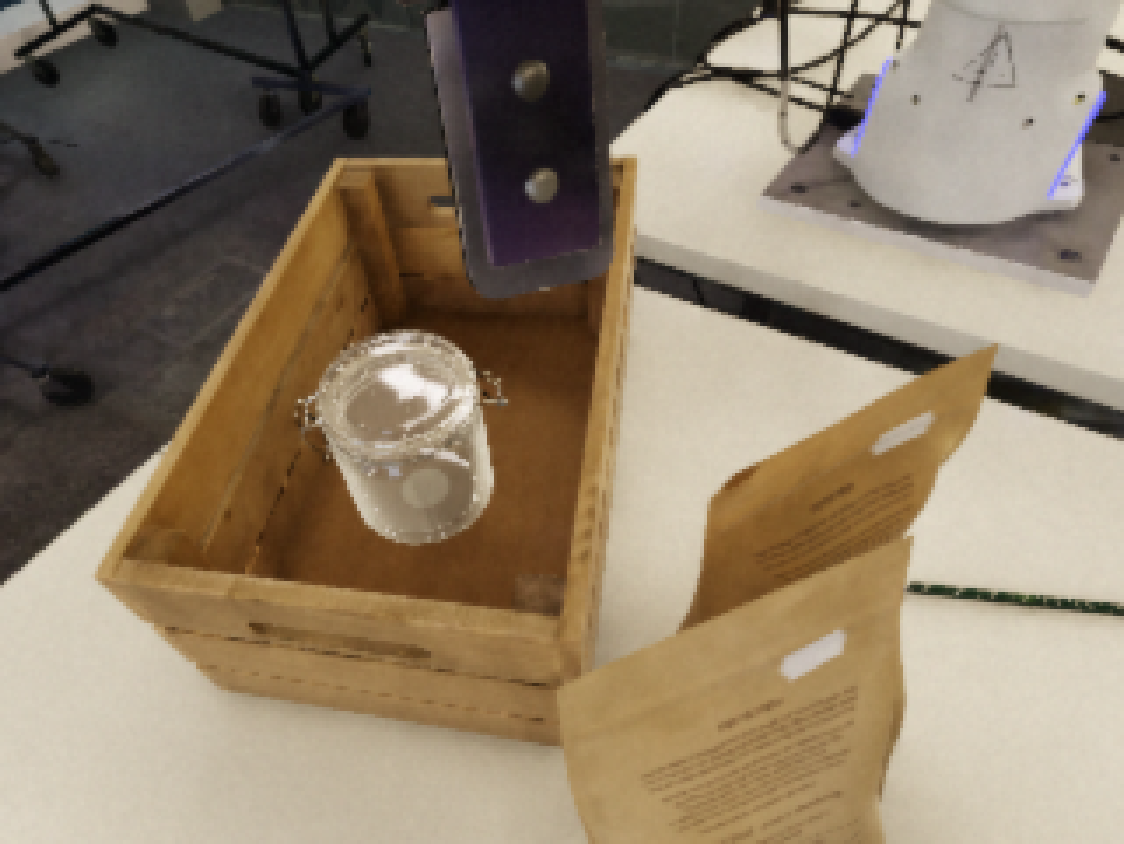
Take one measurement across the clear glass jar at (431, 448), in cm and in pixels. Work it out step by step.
Physical size ≈ 13.1 cm
Edge pixels: (339, 357), (486, 503)
Size in the image = sqrt((486 - 339)^2 + (503 - 357)^2) = 207 px
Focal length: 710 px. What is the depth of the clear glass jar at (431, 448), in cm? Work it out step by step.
Distance = focal length * physical size / size in the image = 710 * 13.1 / 207 = 44.9 cm
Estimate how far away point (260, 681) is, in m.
0.393
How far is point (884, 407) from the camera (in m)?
0.257
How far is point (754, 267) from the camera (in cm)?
57.9
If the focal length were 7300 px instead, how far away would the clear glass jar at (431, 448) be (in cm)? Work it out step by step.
Distance = focal length * physical size / size in the image = 7300 * 13.1 / 207 = 462.0 cm
